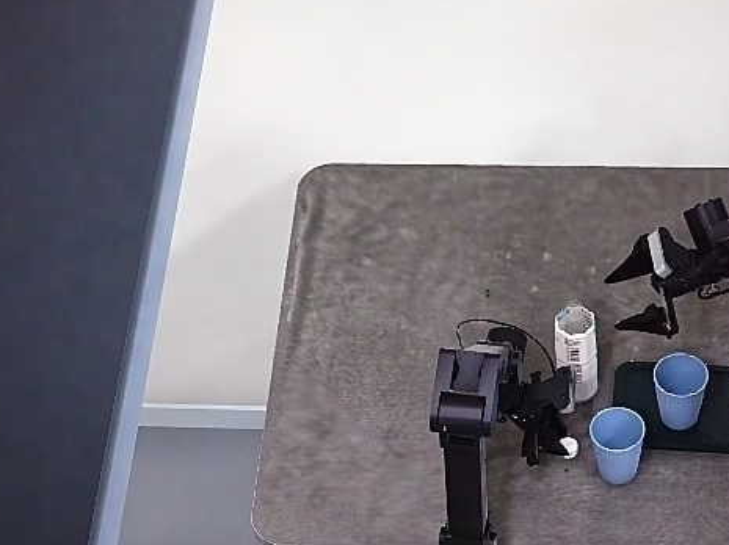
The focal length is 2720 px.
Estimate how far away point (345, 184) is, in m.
4.54
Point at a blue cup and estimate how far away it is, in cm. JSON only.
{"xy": [623, 423], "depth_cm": 409.8}
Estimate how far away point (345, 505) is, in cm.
415.5
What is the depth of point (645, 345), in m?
4.27
